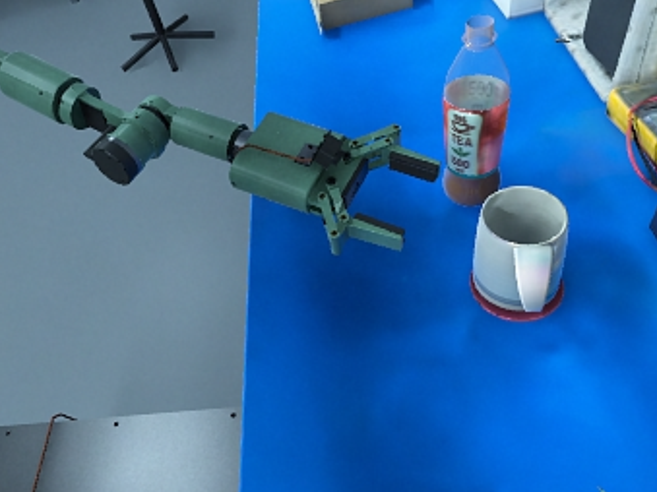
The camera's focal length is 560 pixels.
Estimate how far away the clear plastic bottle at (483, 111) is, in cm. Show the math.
Physical span ≈ 6.1 cm
Endpoints: (444, 110), (507, 112)
Apparent span = √((507 - 444)² + (112 - 110)²) = 63 px
Distance = focal length × physical span / apparent span = 560 × 6.1 / 63 = 54.2 cm
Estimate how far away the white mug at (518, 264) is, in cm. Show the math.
Physical span ≈ 12.2 cm
Endpoints: (514, 309), (526, 186)
Apparent span = √((526 - 514)² + (309 - 186)²) = 124 px
Distance = focal length × physical span / apparent span = 560 × 12.2 / 124 = 55.1 cm
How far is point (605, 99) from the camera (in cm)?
71.9
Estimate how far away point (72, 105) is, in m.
0.670
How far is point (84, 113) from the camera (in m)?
0.689
